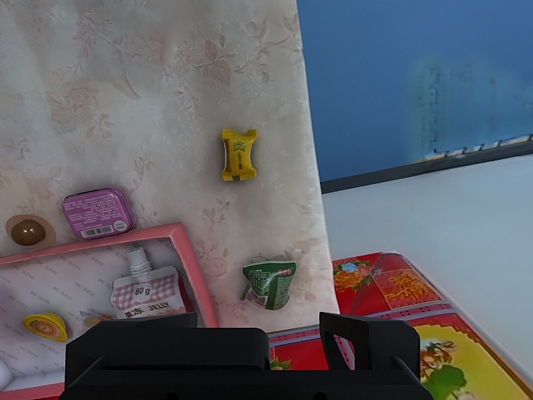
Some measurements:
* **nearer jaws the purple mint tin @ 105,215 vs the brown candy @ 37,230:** purple mint tin
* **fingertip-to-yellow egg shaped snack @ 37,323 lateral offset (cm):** left by 25
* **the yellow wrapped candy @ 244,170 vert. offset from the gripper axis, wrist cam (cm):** up by 11
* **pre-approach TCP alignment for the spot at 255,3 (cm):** left by 0 / up by 24
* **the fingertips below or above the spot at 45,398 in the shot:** above
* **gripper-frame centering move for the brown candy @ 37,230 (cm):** left by 23 / up by 5
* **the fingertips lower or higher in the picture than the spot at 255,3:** lower
